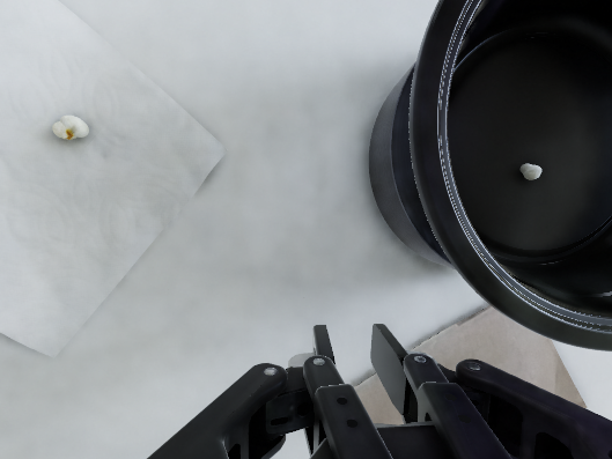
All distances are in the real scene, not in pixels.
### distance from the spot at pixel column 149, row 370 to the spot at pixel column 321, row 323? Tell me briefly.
Roughly 11.8 centimeters.

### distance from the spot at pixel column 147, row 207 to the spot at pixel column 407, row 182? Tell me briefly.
Roughly 16.0 centimeters.

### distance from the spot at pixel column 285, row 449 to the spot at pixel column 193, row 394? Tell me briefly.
Roughly 7.5 centimeters.

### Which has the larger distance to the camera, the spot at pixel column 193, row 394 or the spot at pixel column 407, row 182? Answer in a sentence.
The spot at pixel column 193, row 394 is further.

